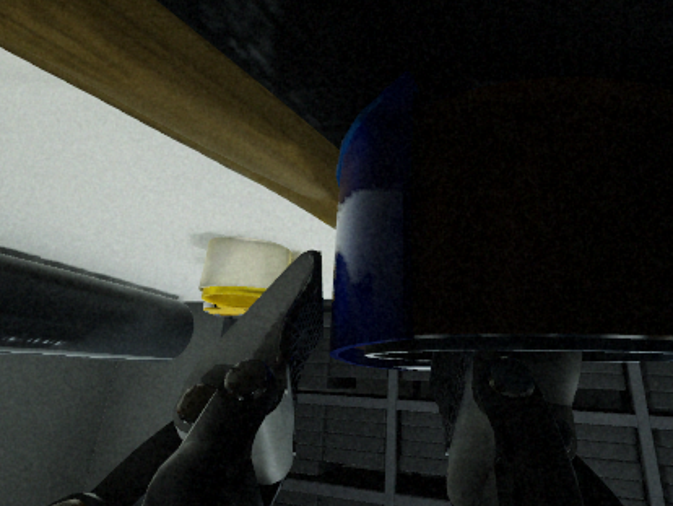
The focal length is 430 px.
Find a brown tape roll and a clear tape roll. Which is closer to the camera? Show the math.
Brown tape roll: at (522, 181), depth ≈ 7.3 cm
Clear tape roll: at (234, 270), depth ≈ 38.5 cm
Comparison: 7.3 < 38.5
Closer: brown tape roll
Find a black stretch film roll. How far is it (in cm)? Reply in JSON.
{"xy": [67, 306], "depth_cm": 52.2}
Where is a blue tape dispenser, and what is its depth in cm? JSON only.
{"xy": [374, 161], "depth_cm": 9.2}
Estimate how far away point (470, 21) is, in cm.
8.1
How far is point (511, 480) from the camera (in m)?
0.062
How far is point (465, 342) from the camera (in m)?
0.074
